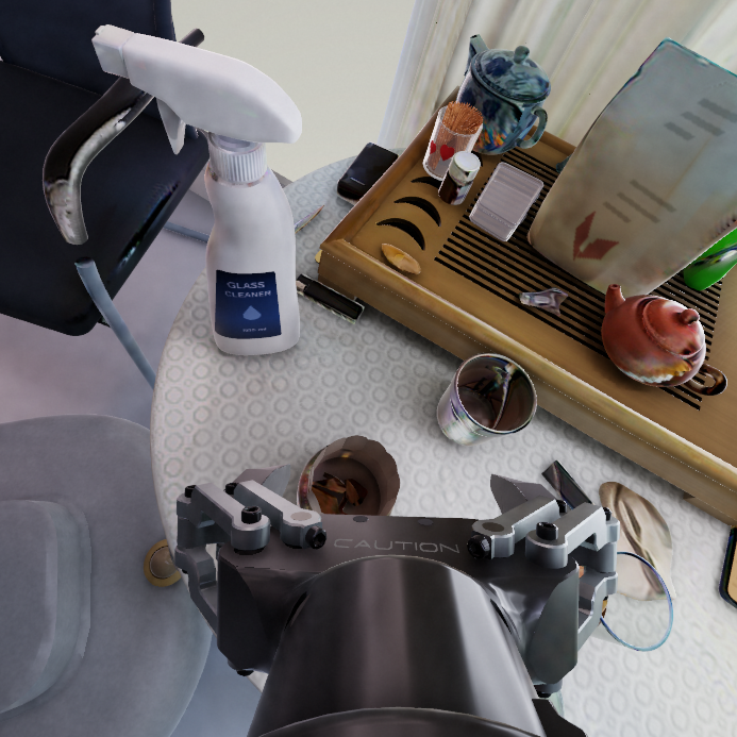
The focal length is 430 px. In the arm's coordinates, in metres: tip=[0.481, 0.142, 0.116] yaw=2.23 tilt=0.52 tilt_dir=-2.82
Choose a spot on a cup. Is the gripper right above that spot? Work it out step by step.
Cup: pixel (488, 382)
Where the gripper would land: (351, 502)
Error right in the image ≈ 0.120 m
Error up in the image ≈ 0.114 m
Image right, in the arm's axes = (cos(yaw), sin(yaw)) = (cos(2.23), sin(2.23)) = (-0.612, 0.790)
Image up, in the arm's axes = (-sin(yaw), cos(yaw)) = (-0.790, -0.612)
Move = error right × image right + error up × image up = 0.120 × (-0.612, 0.790) + 0.114 × (-0.790, -0.612) = (-0.163, 0.025) m
New position = tip + move = (0.481, 0.142) + (-0.163, 0.025) = (0.318, 0.167) m
Distance to move = √((-0.163)² + 0.025²) = 0.165 m
Lined up (within 0.02 m)? 0.165 ≥ 0.02, so no
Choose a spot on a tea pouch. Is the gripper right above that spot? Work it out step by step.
Tea pouch: pixel (654, 166)
Where the gripper would land: (351, 502)
Error right in the image ≈ 0.202 m
Error up in the image ≈ 0.247 m
Image right, in the arm's axes = (cos(yaw), sin(yaw)) = (cos(2.23), sin(2.23)) = (-0.612, 0.790)
Image up, in the arm's axes = (-sin(yaw), cos(yaw)) = (-0.790, -0.612)
Move = error right × image right + error up × image up = 0.202 × (-0.612, 0.790) + 0.247 × (-0.790, -0.612) = (-0.319, 0.008) m
New position = tip + move = (0.481, 0.142) + (-0.319, 0.008) = (0.162, 0.150) m
Distance to move = √((-0.319)² + 0.008²) = 0.319 m
Lined up (within 0.02 m)? 0.319 ≥ 0.02, so no
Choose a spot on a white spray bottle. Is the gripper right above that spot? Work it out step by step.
White spray bottle: pixel (246, 219)
Where the gripper would land: (351, 502)
Error right in the image ≈ -0.095 m
Error up in the image ≈ 0.131 m
Image right, in the arm's axes = (cos(yaw), sin(yaw)) = (cos(2.23), sin(2.23)) = (-0.612, 0.790)
Image up, in the arm's axes = (-sin(yaw), cos(yaw)) = (-0.790, -0.612)
Move = error right × image right + error up × image up = -0.095 × (-0.612, 0.790) + 0.131 × (-0.790, -0.612) = (-0.045, -0.155) m
New position = tip + move = (0.481, 0.142) + (-0.045, -0.155) = (0.436, -0.013) m
Distance to move = √((-0.045)² + (-0.155)²) = 0.161 m
Lined up (within 0.02 m)? 0.161 ≥ 0.02, so no
